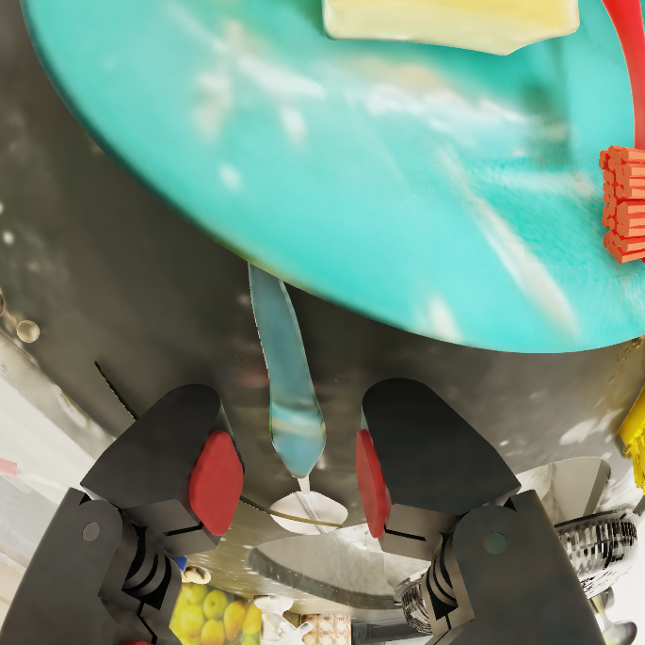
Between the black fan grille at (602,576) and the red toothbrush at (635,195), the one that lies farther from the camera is the black fan grille.
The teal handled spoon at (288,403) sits 4 in from the camera.
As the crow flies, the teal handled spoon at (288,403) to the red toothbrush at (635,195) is 5 in.
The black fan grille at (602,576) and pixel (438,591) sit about 14 in from each other.
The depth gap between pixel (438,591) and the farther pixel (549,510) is 12 in.
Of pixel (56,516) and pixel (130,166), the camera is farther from pixel (56,516).
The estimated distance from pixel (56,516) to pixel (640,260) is 7 in.
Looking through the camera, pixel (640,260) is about 2 in away.
